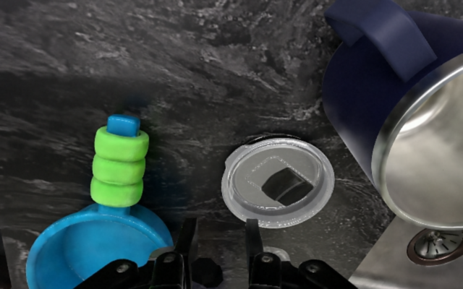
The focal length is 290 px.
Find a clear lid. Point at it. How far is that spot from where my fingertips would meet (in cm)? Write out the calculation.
Where the fingertips would meet: at (221, 233), depth: about 17.3 cm
Clear lid: at (254, 175), depth: about 24.1 cm
Ahead = object depth - fingertip depth = 24.1 - 17.3 = 6.8 cm
Right of the fingertips: about 2.5 cm
Down from the fingertips: about -2.7 cm
Total distance = sqrt(ahead^2 + right^2 + down^2) = sqrt(6.8^2 + 2.5^2 + (-2.7)^2) = 7.7 cm
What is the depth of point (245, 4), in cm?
18.2
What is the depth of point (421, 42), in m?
0.108
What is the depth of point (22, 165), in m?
0.243
